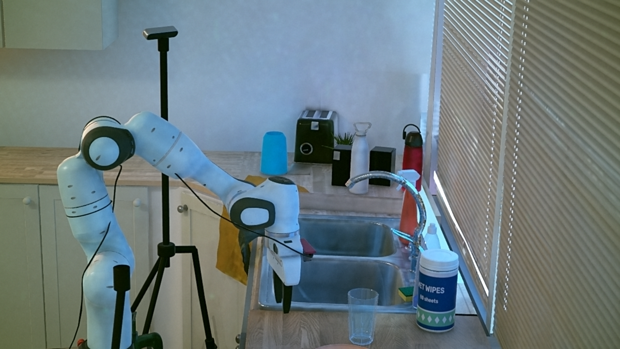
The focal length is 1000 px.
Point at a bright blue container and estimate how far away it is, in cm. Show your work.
Pixel: (272, 146)
Edge pixels: (274, 131), (274, 174)
Apparent size = 174 - 131 = 43 px
True size ≈ 18.9 cm
Depth = focal length * true size / apparent size = 1000 * 18.9 / 43 = 439.5 cm
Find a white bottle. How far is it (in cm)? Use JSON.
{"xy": [358, 151], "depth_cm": 388.8}
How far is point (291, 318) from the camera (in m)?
2.77
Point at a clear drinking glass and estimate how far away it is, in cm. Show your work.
Pixel: (360, 304)
Edge pixels: (363, 287), (363, 345)
Apparent size = 345 - 287 = 58 px
True size ≈ 14.9 cm
Depth = focal length * true size / apparent size = 1000 * 14.9 / 58 = 256.9 cm
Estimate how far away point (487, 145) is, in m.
3.06
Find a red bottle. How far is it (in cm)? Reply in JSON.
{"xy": [411, 150], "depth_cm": 392.2}
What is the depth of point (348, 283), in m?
3.22
